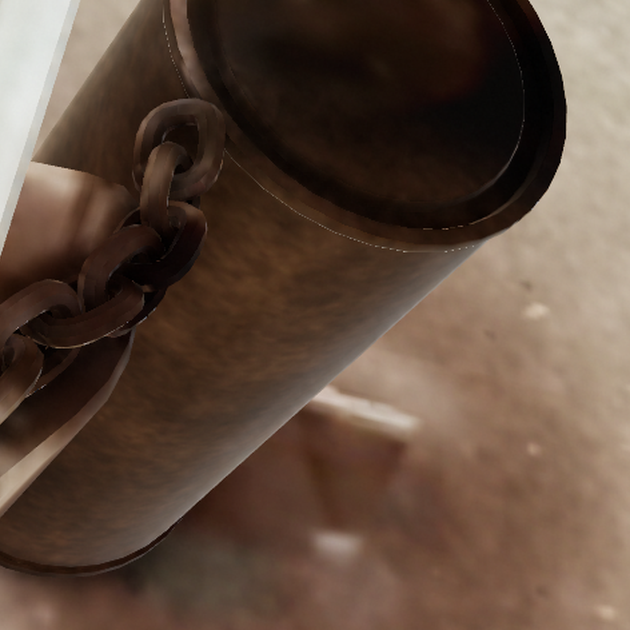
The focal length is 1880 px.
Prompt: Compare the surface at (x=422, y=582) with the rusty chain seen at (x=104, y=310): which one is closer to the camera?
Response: The rusty chain seen at (x=104, y=310).

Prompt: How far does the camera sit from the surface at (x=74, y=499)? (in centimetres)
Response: 51.4 cm.

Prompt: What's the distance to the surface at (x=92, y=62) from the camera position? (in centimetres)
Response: 64.8 cm.

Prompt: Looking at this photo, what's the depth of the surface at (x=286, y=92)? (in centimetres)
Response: 39.7 cm.

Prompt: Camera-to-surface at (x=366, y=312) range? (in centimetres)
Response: 42.7 cm.

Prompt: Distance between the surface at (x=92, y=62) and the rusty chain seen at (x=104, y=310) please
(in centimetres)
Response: 31.8 cm.

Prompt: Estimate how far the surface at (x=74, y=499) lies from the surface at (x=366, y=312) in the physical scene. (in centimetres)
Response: 12.6 cm.

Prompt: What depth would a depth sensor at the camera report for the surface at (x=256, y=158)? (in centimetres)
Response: 38.4 cm.

